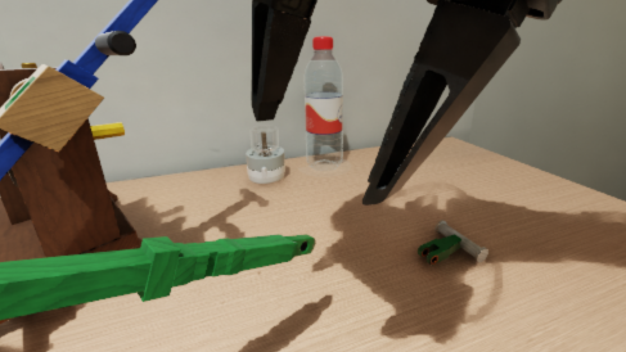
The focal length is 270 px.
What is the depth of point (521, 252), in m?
0.268
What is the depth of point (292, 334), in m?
0.193
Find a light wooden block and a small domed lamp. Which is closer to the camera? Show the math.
Light wooden block: at (30, 117), depth ≈ 14.3 cm
Small domed lamp: at (265, 167), depth ≈ 39.7 cm
Depths: 14.3 < 39.7
Answer: light wooden block
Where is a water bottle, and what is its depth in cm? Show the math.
Pixel: (327, 114)
Endpoints: (325, 50), (325, 177)
Span in pixels = 177 - 50 = 127 px
True span ≈ 19.7 cm
Distance = focal length · true span / span in pixels = 270 · 19.7 / 127 = 41.9 cm
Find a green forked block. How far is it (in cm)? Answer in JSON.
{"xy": [450, 244], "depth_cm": 26.2}
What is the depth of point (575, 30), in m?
0.662
